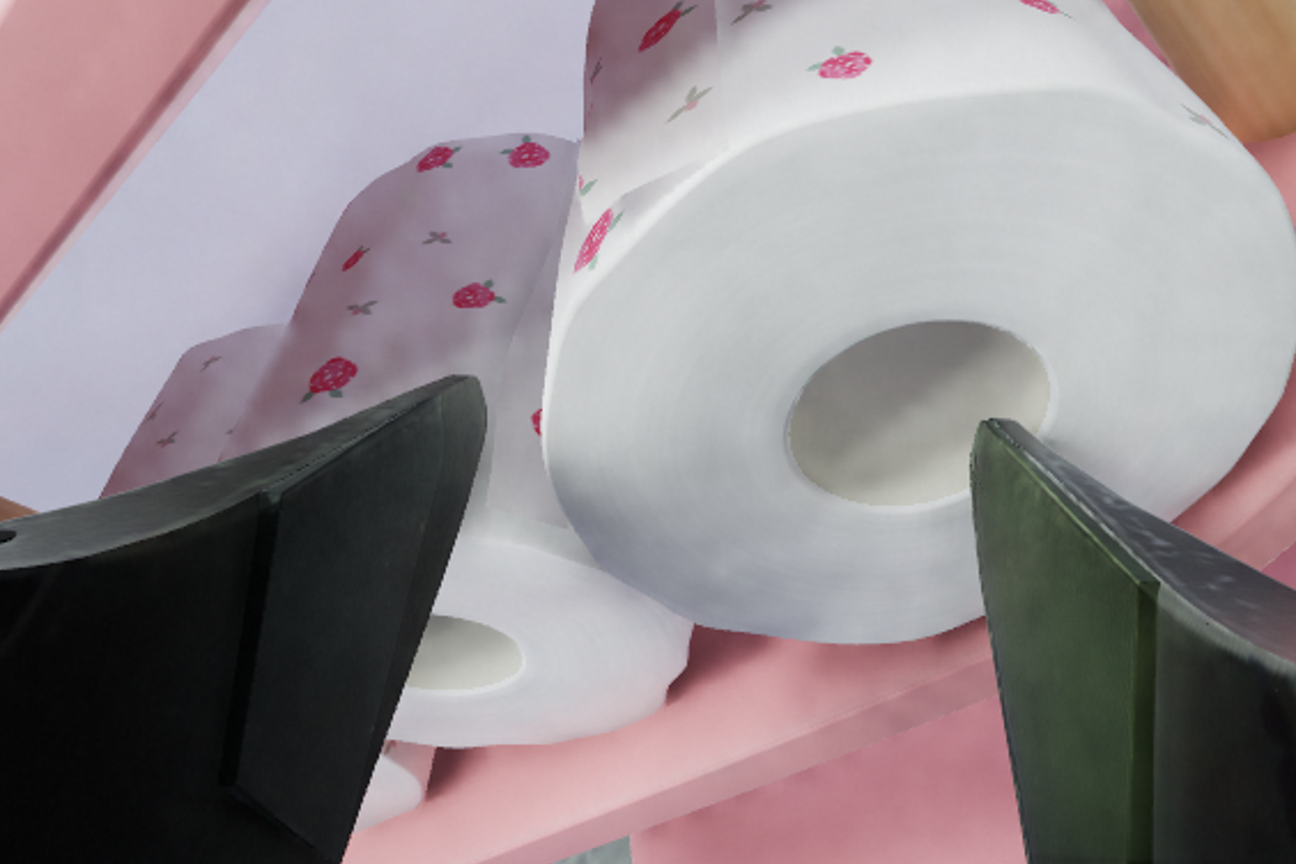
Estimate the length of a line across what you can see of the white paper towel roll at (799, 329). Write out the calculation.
Physical span ≈ 10.5 cm
Endpoints: (583, 542), (1116, 18)
Span in pixels = √((1116 − 583)² + (542 − 18)²) = 747 px
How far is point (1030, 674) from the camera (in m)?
0.11
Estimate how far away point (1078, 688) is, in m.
0.10
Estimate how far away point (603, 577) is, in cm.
17.5
